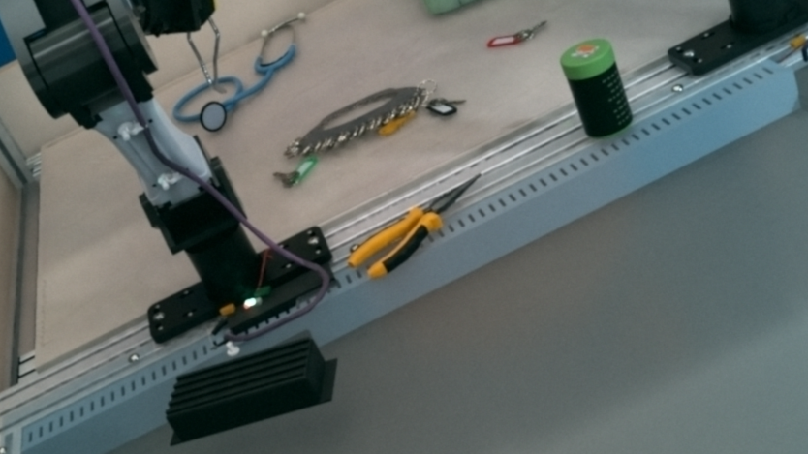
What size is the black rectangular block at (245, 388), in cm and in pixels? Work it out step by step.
Physical size ≈ 15.4 cm
Edges: (164, 412), (337, 363)
Size in the image = √((337 - 164)² + (412 - 363)²) = 180 px
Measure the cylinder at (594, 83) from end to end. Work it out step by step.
Physical size ≈ 9.6 cm
Edges: (581, 42), (613, 136)
Size in the image = √((613 - 581)² + (136 - 42)²) = 99 px
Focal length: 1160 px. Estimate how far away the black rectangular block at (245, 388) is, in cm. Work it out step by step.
Depth = focal length × physical size / size in the image = 1160 × 15.4 / 180 = 99.2 cm
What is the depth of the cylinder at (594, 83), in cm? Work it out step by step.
Depth = focal length × physical size / size in the image = 1160 × 9.6 / 99 = 112.5 cm
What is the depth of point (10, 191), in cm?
185.2
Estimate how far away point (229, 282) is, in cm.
115.5
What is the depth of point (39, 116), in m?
1.86
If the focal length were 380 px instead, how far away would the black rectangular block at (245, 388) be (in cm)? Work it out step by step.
Depth = focal length × physical size / size in the image = 380 × 15.4 / 180 = 32.5 cm
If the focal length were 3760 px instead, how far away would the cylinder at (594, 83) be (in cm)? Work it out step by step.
Depth = focal length × physical size / size in the image = 3760 × 9.6 / 99 = 364.6 cm
